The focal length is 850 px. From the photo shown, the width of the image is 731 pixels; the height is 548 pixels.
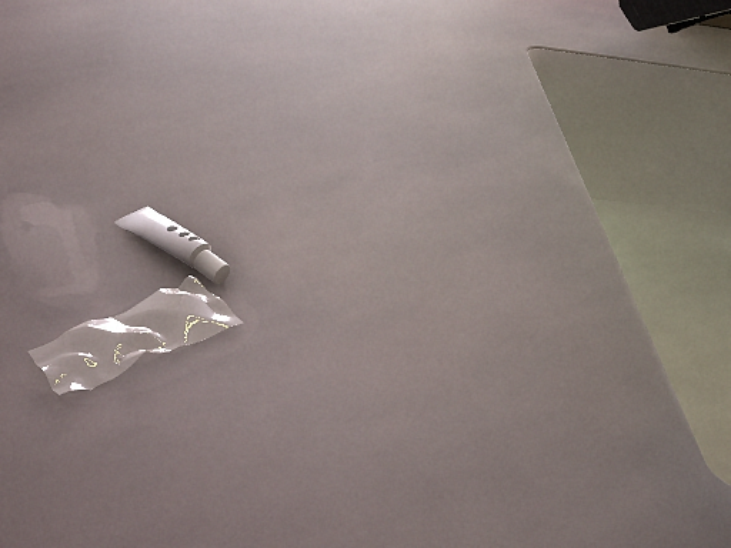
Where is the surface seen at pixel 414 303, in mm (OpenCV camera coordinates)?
(20, 12, 350)

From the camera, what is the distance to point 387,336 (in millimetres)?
333

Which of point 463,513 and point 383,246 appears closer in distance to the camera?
point 463,513

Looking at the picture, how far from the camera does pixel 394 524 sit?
27.0 centimetres

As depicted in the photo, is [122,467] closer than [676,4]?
No

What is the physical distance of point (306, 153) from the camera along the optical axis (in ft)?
1.377

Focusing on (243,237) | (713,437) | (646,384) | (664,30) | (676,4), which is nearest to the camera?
(676,4)

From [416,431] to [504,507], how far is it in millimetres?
40

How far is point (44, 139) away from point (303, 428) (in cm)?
19.8

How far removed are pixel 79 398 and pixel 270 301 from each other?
8.4 cm

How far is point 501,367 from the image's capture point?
0.331 metres

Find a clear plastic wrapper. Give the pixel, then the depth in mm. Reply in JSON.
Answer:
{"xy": [190, 310], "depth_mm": 315}

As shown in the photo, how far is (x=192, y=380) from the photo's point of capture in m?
0.299

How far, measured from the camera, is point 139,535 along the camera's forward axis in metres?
0.252

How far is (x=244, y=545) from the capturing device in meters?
0.255

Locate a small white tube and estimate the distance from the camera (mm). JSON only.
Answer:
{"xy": [172, 236], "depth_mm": 343}

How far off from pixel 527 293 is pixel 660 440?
84 millimetres

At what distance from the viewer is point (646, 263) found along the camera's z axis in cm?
61.6

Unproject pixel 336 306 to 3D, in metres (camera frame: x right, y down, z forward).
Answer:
(-0.012, 0.013, 0.341)
